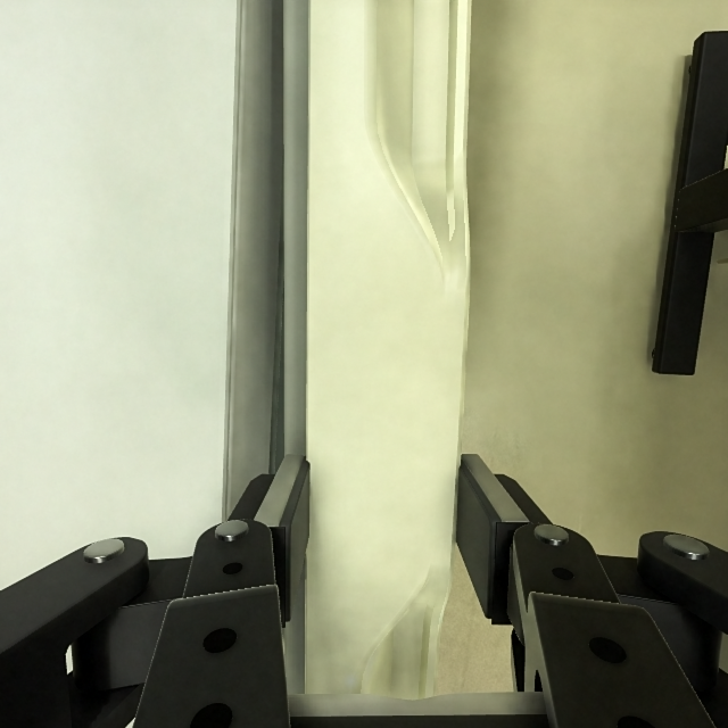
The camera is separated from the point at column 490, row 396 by 94.1cm.
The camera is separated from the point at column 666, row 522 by 93.1cm.
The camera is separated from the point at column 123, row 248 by 10.9cm.
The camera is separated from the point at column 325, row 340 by 10.5cm.
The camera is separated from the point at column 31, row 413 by 11.9cm.
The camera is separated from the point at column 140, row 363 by 11.3cm.
